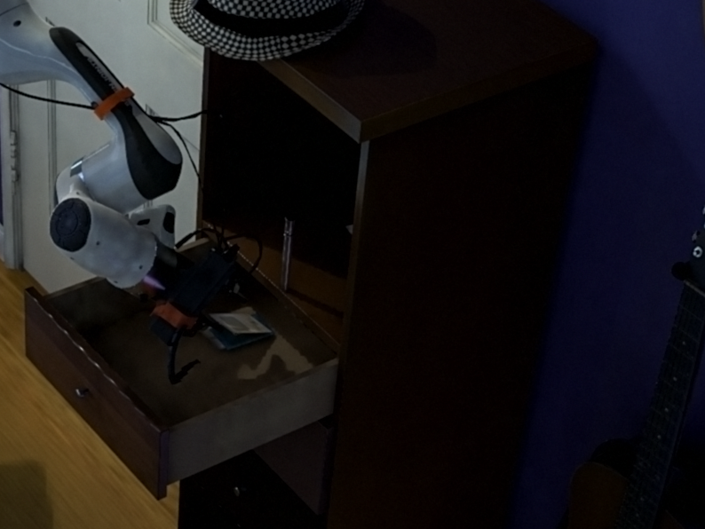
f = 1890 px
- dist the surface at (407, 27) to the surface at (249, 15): 0.22 m
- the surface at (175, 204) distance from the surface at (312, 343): 1.03 m
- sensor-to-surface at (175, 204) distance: 3.73 m
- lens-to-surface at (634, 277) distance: 2.68 m
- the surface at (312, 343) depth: 2.77 m
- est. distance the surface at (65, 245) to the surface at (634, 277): 0.81 m
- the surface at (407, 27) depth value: 2.52 m
